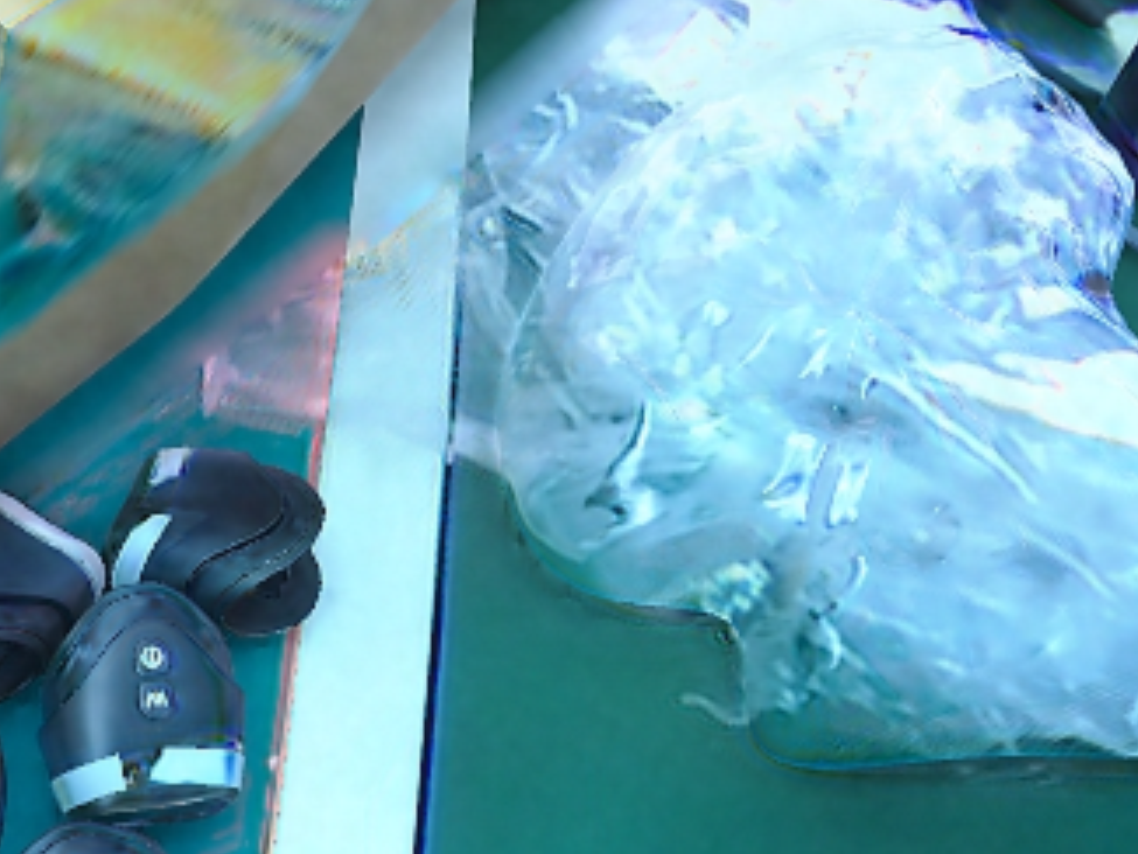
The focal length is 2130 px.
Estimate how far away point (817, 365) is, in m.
0.677
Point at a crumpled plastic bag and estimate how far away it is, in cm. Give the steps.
Position in the image: (905, 418)
Edge pixels: (686, 103), (1054, 755)
Span in the image = √((1054 - 686)² + (755 - 103)²) = 749 px
Physical span ≈ 25.9 cm
Distance from the camera = focal length · physical span / span in the image = 2130 · 25.9 / 749 = 73.7 cm
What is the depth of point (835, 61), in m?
0.819
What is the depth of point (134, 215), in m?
0.514
